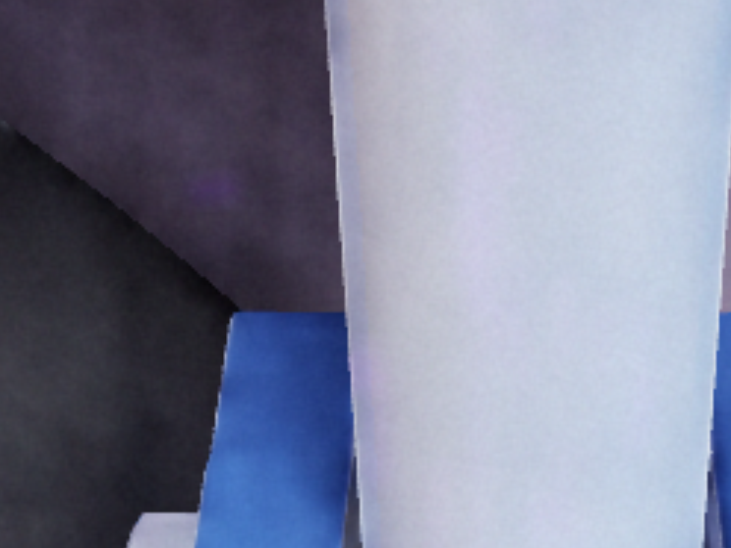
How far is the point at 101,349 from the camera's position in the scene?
28.5cm

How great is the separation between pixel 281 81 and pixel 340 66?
195 millimetres

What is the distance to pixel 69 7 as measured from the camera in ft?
0.941

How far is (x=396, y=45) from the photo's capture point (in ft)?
0.312

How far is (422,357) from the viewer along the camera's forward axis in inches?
4.20

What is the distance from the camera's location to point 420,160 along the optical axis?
9.9 cm

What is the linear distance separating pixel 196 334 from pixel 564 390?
0.201 m

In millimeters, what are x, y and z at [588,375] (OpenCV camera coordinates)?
(12, 6, 106)

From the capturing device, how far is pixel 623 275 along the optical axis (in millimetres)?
102

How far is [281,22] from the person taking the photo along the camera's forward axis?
28.6cm

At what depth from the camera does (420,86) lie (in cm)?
9.6

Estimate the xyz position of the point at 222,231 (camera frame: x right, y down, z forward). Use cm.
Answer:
(-2.2, -0.7, 30.9)

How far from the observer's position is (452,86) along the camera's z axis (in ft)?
0.313

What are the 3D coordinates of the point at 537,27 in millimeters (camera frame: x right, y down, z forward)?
(8, -12, 93)
